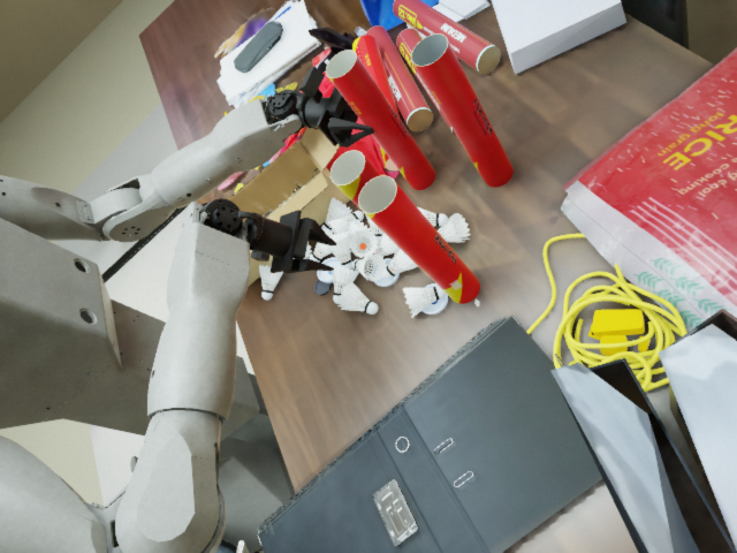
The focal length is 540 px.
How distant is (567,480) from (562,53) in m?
0.811

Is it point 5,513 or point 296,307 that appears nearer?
point 5,513

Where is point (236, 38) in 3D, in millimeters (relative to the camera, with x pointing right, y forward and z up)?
(-418, 1719, 754)

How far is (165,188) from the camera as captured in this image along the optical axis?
1.112m

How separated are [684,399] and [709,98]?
605 millimetres

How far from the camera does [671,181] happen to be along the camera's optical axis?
839mm

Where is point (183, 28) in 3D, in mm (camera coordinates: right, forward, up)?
(-680, 1995, 913)

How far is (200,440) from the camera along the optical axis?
2.053ft

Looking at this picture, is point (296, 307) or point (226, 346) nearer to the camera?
point (226, 346)

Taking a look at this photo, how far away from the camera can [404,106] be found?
116.8 cm

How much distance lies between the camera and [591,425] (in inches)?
21.03

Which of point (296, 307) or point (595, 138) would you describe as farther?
point (296, 307)

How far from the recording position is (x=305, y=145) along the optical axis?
117.7 cm

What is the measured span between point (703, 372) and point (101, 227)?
1107mm

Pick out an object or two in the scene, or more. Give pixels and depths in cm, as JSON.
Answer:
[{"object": "shuttlecock", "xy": [352, 297], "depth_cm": 105.1}, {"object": "yellow cord", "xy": [617, 328], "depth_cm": 79.8}]

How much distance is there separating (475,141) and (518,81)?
0.290 meters

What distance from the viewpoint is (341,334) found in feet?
3.542

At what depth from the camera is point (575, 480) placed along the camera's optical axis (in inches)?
29.92
